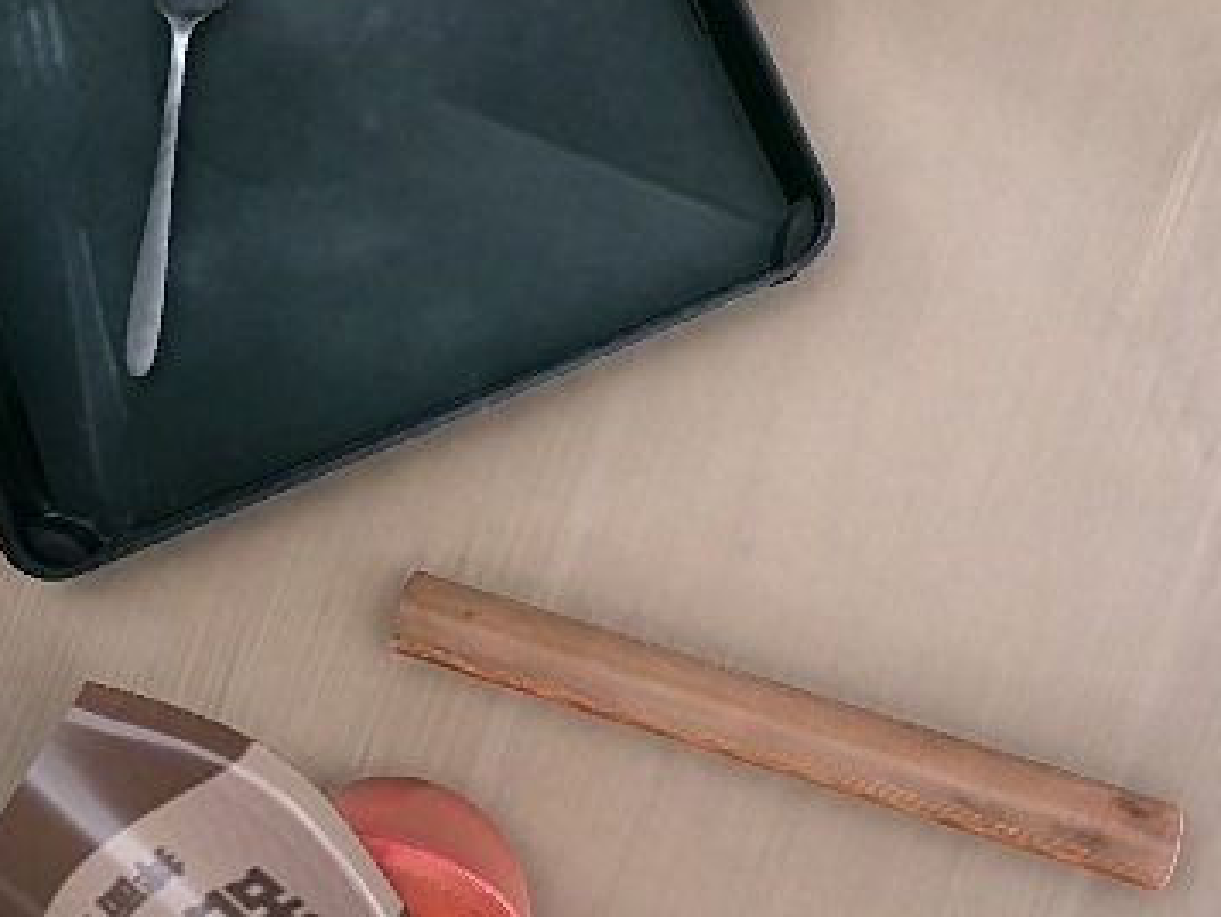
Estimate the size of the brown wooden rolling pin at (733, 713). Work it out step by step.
True span ≈ 24.1 cm
Edges: (397, 609), (1175, 850)
Apparent span = √((1175 - 397)² + (850 - 609)²) = 814 px
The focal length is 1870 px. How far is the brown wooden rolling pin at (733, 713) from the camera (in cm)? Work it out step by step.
Distance = focal length × true span / apparent span = 1870 × 24.1 / 814 = 55.4 cm
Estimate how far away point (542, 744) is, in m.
0.594
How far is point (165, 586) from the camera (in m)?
0.612
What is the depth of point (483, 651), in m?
0.572
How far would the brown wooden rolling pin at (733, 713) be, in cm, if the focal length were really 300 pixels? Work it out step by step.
Distance = focal length × true span / apparent span = 300 × 24.1 / 814 = 8.9 cm
